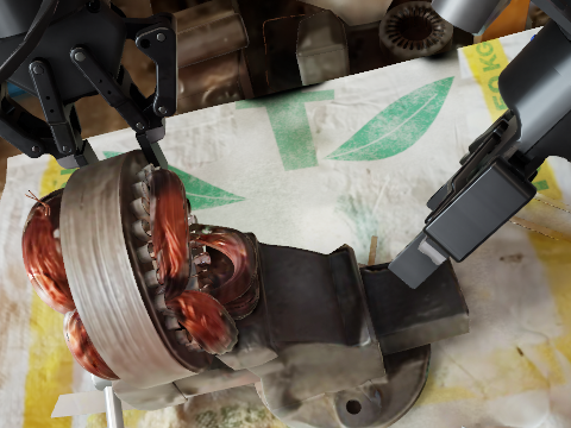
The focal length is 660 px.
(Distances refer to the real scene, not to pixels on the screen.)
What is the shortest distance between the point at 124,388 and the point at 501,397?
31.0 centimetres

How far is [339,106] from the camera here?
754 millimetres

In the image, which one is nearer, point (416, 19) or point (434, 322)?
point (434, 322)

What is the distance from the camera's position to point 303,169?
2.348 ft

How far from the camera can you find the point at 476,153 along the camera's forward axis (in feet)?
1.222

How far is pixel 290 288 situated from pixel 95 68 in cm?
21.5

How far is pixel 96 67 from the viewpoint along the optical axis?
15.42 inches

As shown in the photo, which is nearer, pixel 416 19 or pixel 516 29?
pixel 516 29

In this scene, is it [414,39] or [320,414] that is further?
[414,39]

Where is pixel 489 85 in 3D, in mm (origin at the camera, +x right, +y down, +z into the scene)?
(230, -145, 735)

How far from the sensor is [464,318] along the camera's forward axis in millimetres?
526

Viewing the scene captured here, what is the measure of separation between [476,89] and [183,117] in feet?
1.113

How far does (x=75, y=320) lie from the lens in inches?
14.75

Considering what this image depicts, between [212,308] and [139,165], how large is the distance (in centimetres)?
10.6

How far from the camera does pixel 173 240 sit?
0.376 m

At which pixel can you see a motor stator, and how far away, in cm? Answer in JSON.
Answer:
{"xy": [157, 331], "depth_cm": 37.0}

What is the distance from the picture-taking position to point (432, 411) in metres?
0.558

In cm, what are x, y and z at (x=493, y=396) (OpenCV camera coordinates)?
(17.7, 15.6, 55.6)
